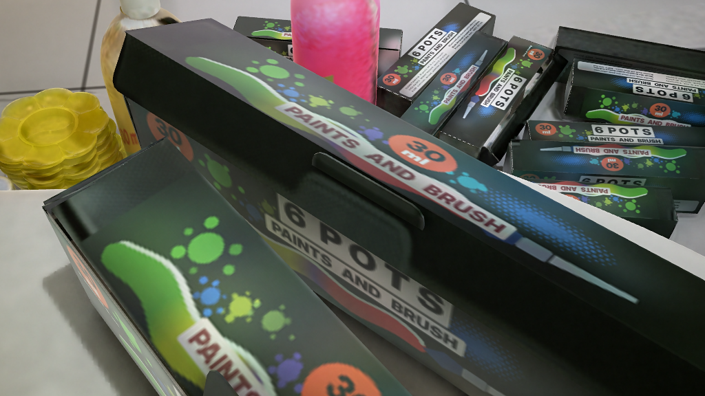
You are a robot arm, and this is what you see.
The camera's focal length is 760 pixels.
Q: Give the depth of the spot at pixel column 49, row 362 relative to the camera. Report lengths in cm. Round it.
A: around 19 centimetres
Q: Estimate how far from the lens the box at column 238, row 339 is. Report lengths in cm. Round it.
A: around 15 centimetres
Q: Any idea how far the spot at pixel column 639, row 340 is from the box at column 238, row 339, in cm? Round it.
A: around 7 centimetres
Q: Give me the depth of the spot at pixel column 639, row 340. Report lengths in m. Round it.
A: around 0.14 metres
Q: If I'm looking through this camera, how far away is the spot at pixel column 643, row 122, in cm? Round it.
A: around 68 centimetres
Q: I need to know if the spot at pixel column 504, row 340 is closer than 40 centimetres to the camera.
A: yes
